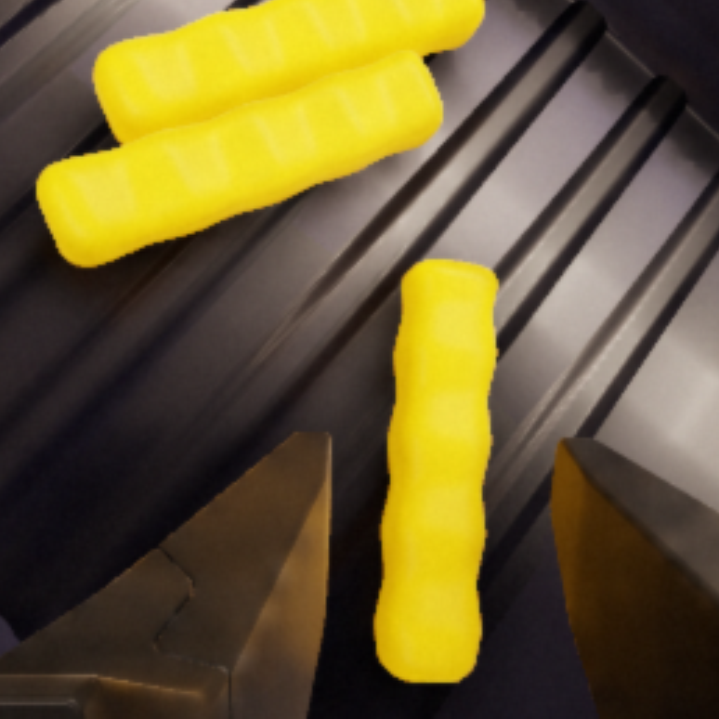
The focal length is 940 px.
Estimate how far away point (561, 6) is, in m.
0.148
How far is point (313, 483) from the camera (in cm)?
9.1
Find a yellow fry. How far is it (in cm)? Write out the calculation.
Location: (419, 639)
Edge pixels: (424, 682), (446, 259)
Apparent span = sqrt((446 - 424)**2 + (682 - 259)**2) = 424 px
True span ~ 5.2 cm
Distance from the camera = focal length * true span / apparent span = 940 * 5.2 / 424 = 11.5 cm
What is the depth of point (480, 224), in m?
0.137
